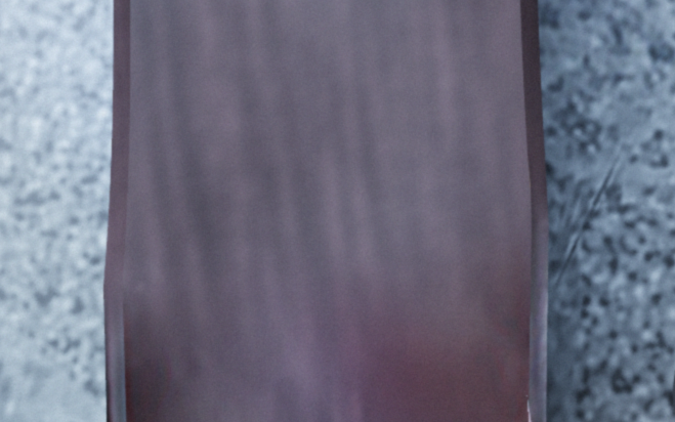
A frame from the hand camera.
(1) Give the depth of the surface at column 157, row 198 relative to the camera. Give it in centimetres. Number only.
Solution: 18.3
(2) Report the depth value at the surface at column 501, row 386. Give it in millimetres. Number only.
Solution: 180
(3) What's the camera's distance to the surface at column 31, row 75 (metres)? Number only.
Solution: 0.262
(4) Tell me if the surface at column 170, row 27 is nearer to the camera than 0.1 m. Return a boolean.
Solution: False
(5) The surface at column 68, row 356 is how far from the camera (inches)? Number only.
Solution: 10.3
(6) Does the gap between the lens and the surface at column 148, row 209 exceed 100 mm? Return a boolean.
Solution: True
